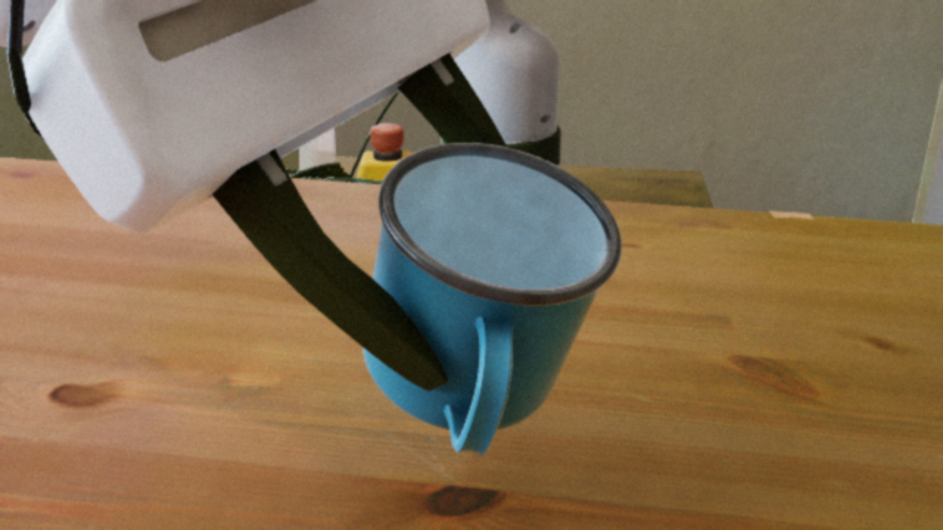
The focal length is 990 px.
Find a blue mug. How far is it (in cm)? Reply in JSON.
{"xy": [512, 223], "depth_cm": 40.8}
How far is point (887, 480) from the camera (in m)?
0.417
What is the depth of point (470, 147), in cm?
38.6
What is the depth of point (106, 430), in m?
0.437
